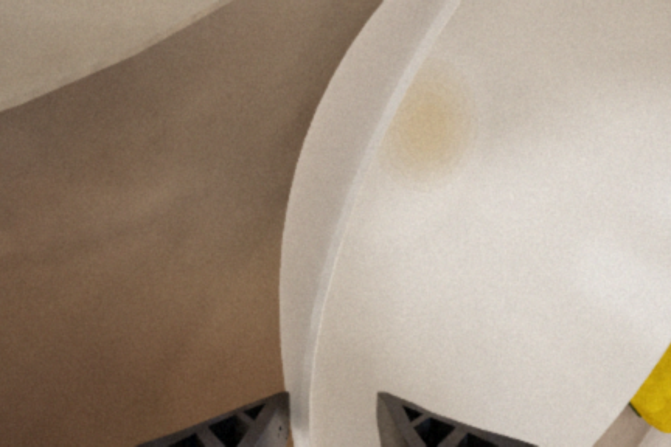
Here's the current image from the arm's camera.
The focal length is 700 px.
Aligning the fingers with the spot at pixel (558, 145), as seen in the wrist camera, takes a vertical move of 1.2 in up.
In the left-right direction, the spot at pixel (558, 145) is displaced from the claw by 2.7 in right.
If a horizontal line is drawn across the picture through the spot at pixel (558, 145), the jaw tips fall below it.
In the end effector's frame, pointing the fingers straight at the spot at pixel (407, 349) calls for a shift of 0.8 in right and 1.0 in down.
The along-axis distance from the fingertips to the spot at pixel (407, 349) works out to 3.3 in.
